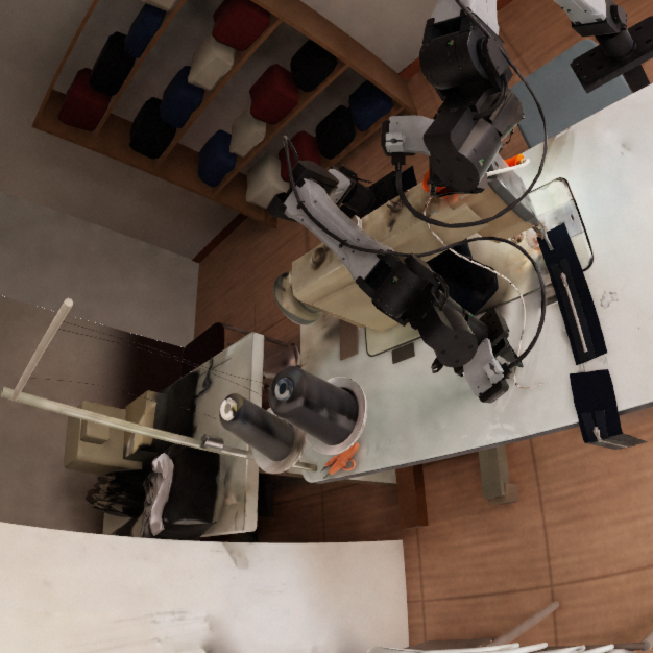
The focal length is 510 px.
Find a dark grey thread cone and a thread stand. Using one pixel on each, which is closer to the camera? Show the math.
Dark grey thread cone: pixel (304, 393), depth ≈ 71.2 cm
Thread stand: pixel (362, 403), depth ≈ 79.2 cm
Compare the depths: 71.2 < 79.2
Closer to the camera: dark grey thread cone
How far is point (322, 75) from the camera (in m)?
2.19
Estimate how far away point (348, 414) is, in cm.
77.9
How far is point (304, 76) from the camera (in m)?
2.19
